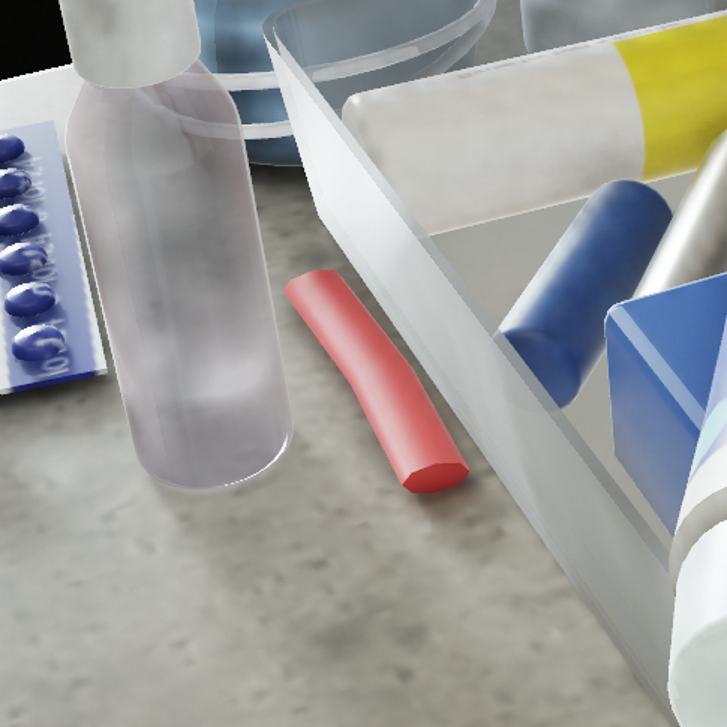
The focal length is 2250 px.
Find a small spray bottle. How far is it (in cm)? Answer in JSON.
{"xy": [126, 138], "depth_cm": 34.5}
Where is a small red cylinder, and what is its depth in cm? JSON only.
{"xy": [367, 369], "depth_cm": 40.1}
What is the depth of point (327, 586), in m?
0.36
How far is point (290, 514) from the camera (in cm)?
37.8
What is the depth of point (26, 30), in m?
1.26
